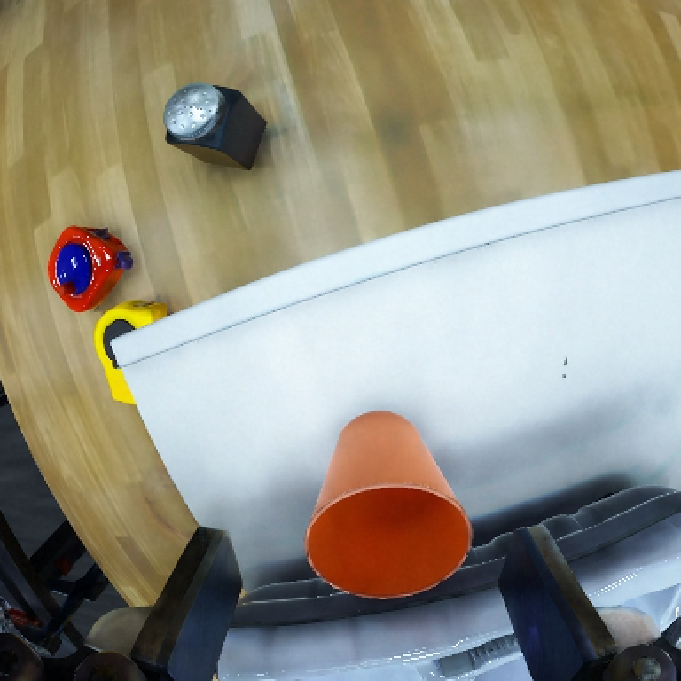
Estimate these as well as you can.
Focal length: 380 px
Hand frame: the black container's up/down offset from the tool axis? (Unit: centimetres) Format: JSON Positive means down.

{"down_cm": -13.0}

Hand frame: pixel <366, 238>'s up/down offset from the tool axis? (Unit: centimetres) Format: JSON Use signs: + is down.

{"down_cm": -7.6}

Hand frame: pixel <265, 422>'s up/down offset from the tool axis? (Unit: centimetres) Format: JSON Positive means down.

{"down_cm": -0.8}

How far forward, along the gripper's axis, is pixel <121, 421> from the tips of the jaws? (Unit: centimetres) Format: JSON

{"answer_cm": 16.3}

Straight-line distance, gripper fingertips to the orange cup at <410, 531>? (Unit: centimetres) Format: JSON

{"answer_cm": 3.0}

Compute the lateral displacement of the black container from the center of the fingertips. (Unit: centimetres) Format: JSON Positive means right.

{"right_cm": -7.6}

